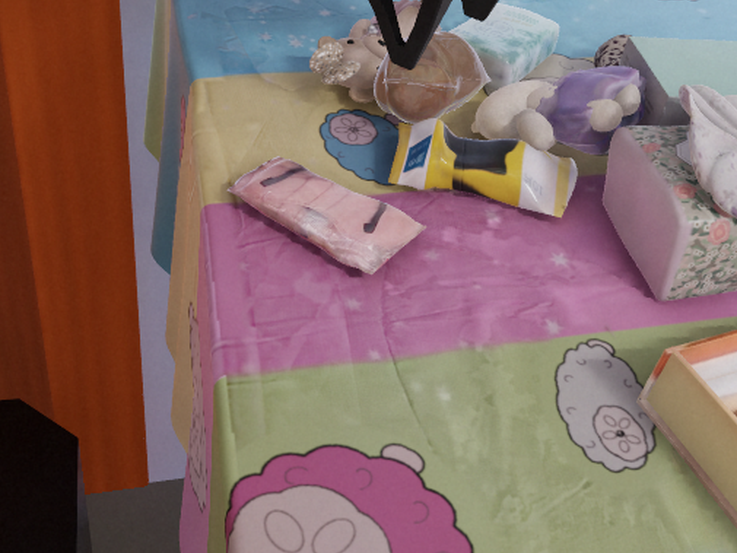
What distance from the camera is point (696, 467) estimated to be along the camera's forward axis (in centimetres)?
45.7

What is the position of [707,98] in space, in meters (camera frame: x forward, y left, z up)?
(0.530, -0.173, 0.091)

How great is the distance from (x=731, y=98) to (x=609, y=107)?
6.4 cm

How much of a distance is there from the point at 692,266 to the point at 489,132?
0.515ft

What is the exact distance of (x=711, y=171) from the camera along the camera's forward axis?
0.503 metres

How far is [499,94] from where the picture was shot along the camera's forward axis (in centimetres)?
62.9

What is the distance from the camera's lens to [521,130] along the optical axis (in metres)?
0.602

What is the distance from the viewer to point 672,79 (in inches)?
22.88

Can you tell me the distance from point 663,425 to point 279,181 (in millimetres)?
235

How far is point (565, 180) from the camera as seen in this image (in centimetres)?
59.2

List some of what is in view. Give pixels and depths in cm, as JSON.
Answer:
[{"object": "pink packet", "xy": [324, 215], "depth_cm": 54.7}, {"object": "cream teddy bear", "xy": [574, 110], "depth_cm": 58.2}]

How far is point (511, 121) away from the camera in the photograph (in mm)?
617

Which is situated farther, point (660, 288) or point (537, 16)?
point (537, 16)

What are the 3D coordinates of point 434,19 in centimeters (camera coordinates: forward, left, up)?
(54.7, -3.5, 13.6)

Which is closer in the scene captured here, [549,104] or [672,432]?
[672,432]

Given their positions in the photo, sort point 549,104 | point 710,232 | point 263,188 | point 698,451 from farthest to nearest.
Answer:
point 549,104 → point 263,188 → point 710,232 → point 698,451

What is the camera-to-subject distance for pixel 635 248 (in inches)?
22.10

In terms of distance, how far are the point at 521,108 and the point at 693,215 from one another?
0.480 ft
